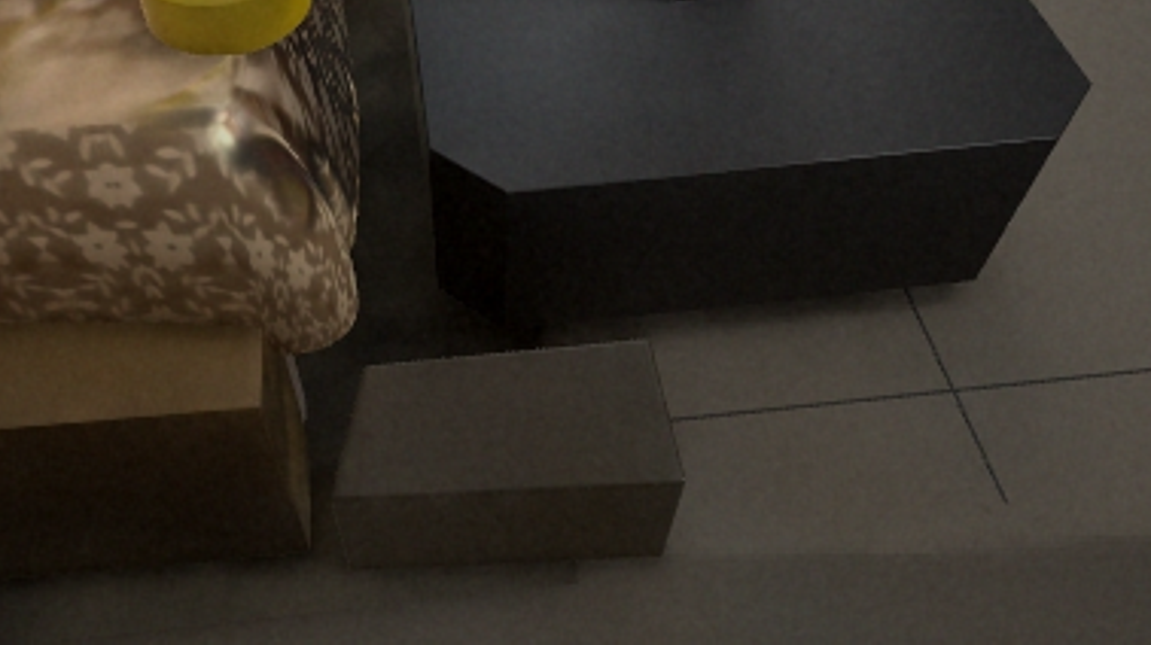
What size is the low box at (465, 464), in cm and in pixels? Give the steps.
Physical size ≈ 27.2 cm
Opposite edges: (335, 477), (675, 445)
Apparent size = √((675 − 335)² + (477 − 445)²) = 342 px
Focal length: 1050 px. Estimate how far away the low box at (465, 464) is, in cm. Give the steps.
Depth = focal length × physical size / apparent size = 1050 × 27.2 / 342 = 83.5 cm
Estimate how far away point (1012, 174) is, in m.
0.938
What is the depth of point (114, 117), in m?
0.674
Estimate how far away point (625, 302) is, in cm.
103.2
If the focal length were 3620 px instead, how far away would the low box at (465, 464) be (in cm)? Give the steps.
Depth = focal length × physical size / apparent size = 3620 × 27.2 / 342 = 287.9 cm
